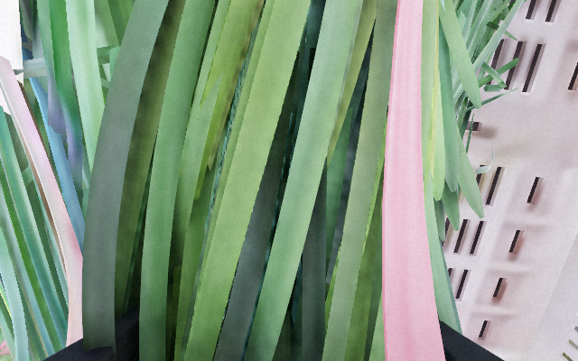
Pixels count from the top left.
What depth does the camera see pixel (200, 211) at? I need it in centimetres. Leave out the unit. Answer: 8.1
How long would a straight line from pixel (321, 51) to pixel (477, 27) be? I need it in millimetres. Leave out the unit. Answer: 91
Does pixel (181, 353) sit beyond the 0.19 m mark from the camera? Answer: no
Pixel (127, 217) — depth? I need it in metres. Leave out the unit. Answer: 0.077
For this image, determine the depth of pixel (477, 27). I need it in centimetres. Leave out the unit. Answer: 11.4
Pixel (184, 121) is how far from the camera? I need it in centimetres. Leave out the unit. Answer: 7.2
